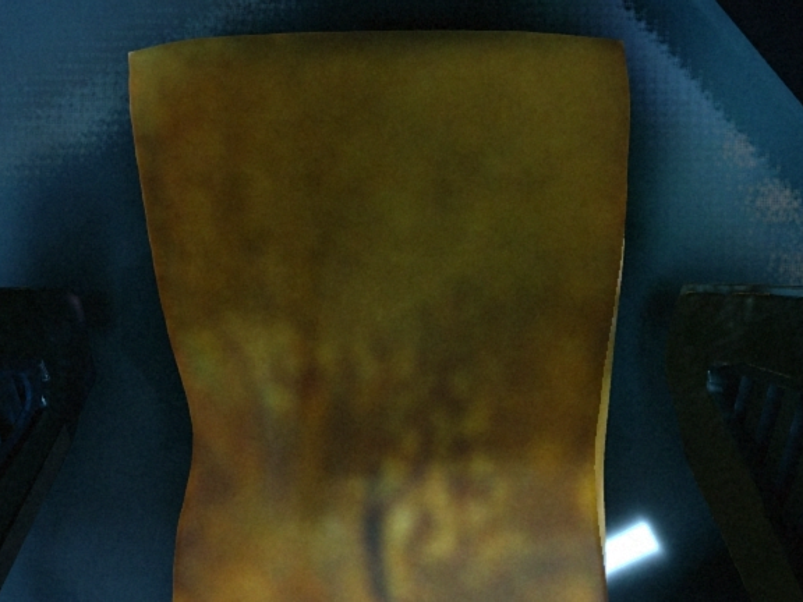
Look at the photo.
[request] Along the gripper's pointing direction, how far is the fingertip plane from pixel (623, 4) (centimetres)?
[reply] 2.0 cm
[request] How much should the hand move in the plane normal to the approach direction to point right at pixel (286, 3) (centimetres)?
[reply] 1.3 cm left, 4.4 cm up
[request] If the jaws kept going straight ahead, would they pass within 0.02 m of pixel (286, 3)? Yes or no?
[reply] no
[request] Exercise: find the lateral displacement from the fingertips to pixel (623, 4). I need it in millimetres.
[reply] 36 mm right
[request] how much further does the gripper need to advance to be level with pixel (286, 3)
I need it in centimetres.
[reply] 2.0 cm
